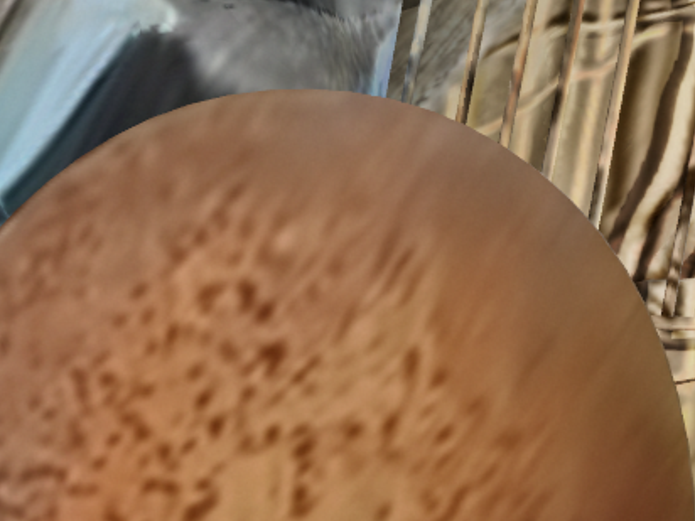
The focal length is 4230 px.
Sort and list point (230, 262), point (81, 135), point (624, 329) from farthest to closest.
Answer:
point (81, 135) > point (230, 262) > point (624, 329)

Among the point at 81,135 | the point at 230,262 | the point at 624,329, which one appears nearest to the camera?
the point at 624,329

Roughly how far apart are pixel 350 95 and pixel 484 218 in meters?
0.077

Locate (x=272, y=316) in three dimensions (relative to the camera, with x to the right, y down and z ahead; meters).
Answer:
(-0.031, 0.023, 1.736)

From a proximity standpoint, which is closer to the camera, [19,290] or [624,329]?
[624,329]

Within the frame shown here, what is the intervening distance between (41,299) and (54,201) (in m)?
0.042

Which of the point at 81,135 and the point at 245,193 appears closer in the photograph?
the point at 245,193

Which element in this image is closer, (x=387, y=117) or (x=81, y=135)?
(x=387, y=117)

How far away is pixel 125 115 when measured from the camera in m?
1.840

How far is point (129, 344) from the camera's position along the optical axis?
175.8cm

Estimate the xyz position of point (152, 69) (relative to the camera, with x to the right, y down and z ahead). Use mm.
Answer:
(-84, -82, 1823)

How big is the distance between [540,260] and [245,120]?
0.146m

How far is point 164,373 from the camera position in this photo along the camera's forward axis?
175.3cm

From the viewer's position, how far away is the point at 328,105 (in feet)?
5.610

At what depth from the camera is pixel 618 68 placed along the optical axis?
1.862 metres

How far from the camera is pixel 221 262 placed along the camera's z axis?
1.743 metres

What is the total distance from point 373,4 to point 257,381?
8.73 inches

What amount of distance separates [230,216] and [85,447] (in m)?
0.115

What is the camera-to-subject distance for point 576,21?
6.163ft

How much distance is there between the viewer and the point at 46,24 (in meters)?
1.833

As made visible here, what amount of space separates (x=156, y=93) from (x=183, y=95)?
0.044 ft

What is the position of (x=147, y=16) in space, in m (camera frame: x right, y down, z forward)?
(-0.086, -0.105, 1.817)

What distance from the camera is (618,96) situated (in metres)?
1.857
